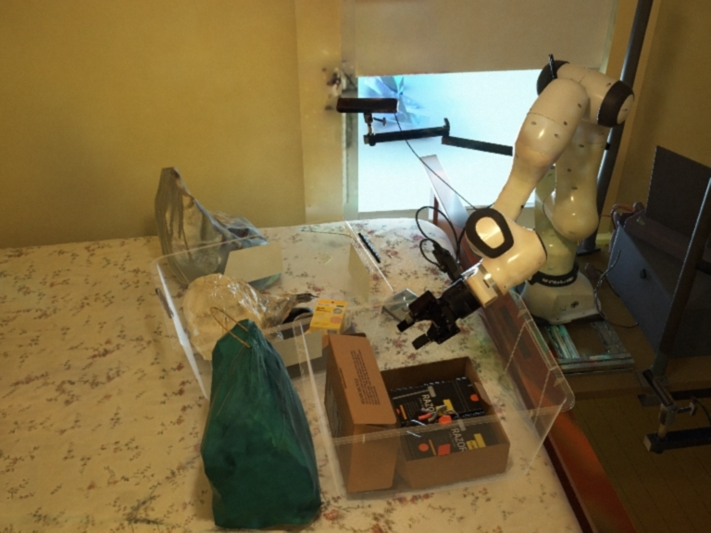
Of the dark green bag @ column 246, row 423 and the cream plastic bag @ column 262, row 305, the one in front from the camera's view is the dark green bag.
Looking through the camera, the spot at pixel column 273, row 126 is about 261 cm away.
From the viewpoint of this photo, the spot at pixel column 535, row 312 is 213 cm away.
